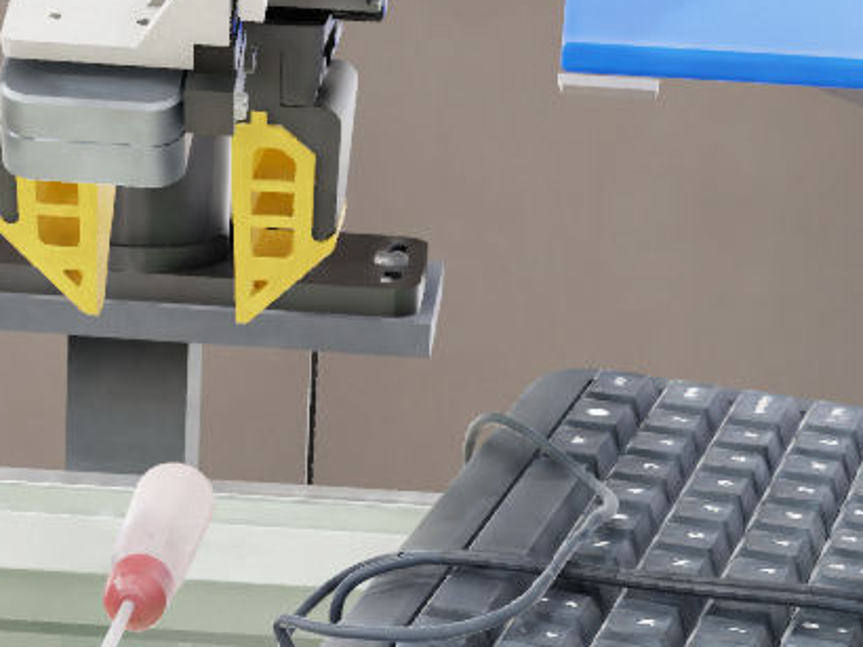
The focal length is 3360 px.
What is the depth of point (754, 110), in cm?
250.4
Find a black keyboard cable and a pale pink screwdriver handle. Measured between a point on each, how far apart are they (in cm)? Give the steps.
Black keyboard cable: at (291, 622), depth: about 70.6 cm
Pale pink screwdriver handle: at (173, 538), depth: about 88.6 cm
Gap in the image plane: about 3.7 cm
Depth gap = 88.6 - 70.6 = 18.0 cm
Total distance = sqrt(gap in the image plane^2 + depth gap^2) = sqrt(3.7^2 + 18.0^2) = 18.4 cm
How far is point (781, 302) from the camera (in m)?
2.54
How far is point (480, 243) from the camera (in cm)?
254.3
